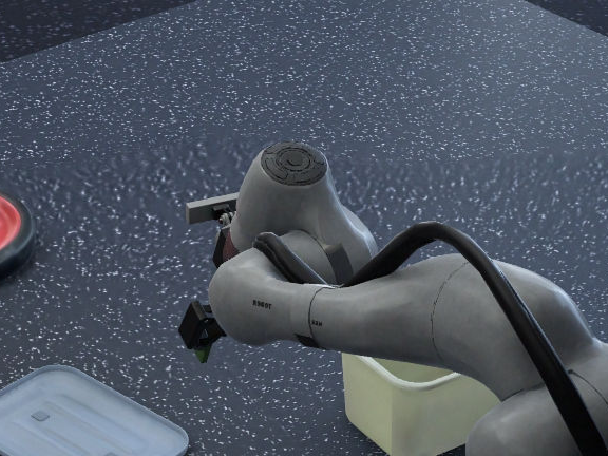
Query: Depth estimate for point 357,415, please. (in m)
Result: It's roughly 2.71 m from the lens.
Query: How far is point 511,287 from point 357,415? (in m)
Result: Approximately 1.09 m.
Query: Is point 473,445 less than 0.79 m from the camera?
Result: No
